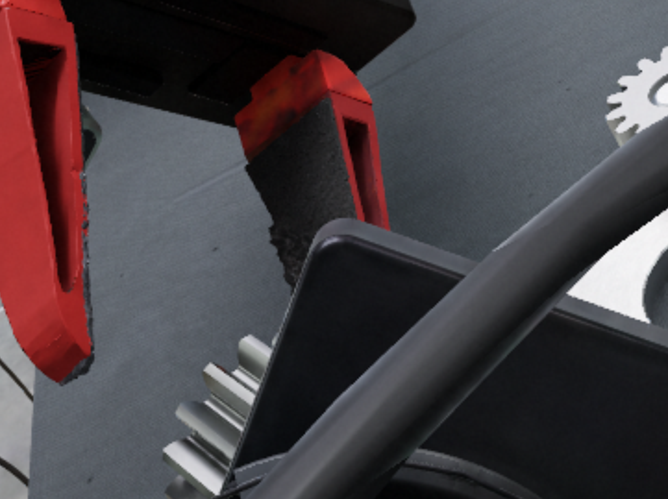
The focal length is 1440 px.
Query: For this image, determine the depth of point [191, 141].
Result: 62.7 cm
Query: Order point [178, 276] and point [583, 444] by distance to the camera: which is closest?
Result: Point [583, 444]
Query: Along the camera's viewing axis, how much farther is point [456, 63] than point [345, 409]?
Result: 48.1 cm
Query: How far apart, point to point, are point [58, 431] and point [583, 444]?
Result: 38.7 cm
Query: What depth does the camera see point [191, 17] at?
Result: 29.1 cm
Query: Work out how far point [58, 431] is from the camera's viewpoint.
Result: 52.6 cm
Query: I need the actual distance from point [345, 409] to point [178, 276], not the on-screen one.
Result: 48.1 cm
